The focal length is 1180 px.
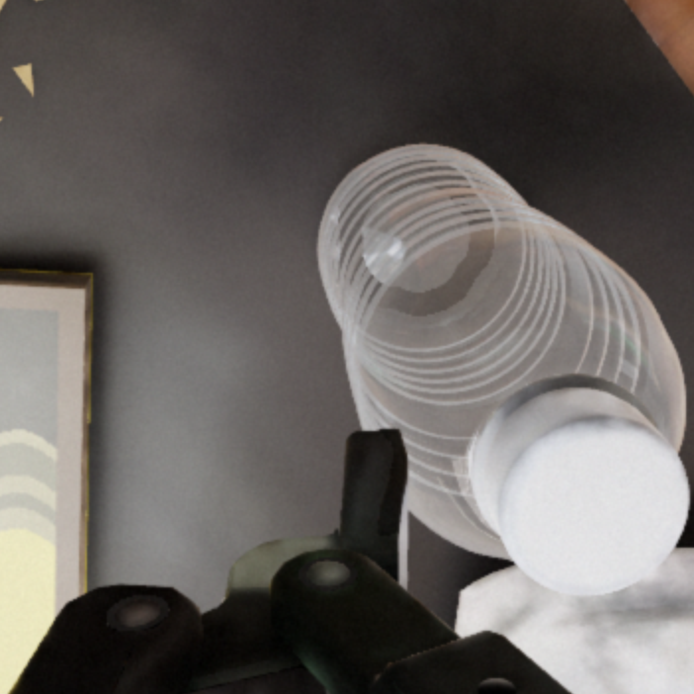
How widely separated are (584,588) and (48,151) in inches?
8.91

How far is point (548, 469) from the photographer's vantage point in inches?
6.88

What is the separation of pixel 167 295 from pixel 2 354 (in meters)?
0.051

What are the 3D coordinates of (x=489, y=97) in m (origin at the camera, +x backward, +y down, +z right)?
(-0.352, -0.075, 0.043)

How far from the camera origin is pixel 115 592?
0.118 meters

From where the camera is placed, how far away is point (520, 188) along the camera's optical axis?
1.185 feet

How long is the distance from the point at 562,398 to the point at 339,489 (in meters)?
0.210

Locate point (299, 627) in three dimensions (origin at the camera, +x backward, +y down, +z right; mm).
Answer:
(-113, 27, -4)

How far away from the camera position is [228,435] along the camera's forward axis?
377mm

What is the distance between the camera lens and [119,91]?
13.49 inches

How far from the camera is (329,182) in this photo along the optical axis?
35.6 cm

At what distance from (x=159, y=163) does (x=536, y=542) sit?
20.9cm

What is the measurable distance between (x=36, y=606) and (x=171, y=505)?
0.050 meters

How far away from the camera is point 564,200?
1.192 feet

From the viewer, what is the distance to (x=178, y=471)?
37.9 cm

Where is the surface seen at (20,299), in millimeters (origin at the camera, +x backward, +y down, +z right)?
(-340, -14, -93)

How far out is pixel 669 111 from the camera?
0.358m
